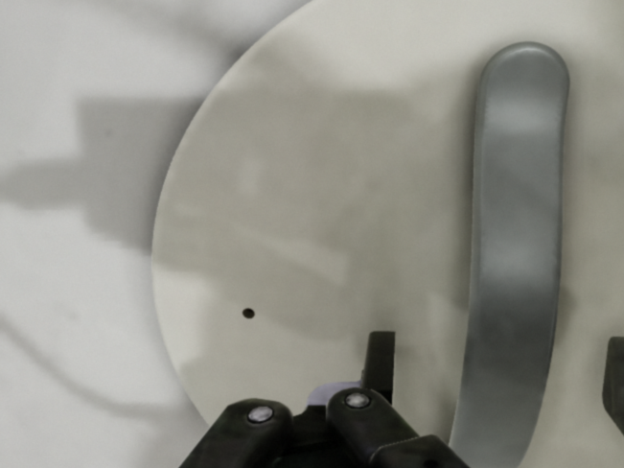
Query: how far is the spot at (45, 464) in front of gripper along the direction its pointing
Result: 4 cm
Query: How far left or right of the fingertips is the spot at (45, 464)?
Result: left 16 cm
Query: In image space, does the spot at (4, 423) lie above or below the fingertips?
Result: below
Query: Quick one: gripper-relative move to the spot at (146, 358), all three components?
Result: left 12 cm, down 2 cm and forward 3 cm
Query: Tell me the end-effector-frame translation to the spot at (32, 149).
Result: left 14 cm, up 6 cm and forward 1 cm
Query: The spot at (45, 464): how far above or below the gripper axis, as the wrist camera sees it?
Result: down 7 cm
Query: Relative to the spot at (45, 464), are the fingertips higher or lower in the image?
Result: higher
